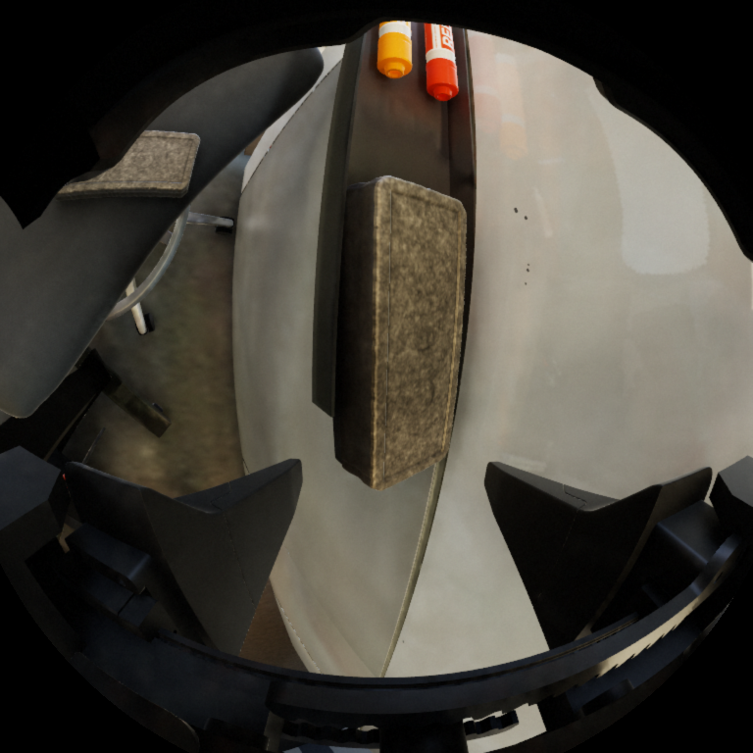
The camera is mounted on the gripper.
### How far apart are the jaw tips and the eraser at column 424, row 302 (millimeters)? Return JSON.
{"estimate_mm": 68}

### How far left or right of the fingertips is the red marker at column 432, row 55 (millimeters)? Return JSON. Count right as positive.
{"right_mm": 25}

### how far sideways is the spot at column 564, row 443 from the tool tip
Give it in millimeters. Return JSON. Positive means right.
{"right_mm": 77}

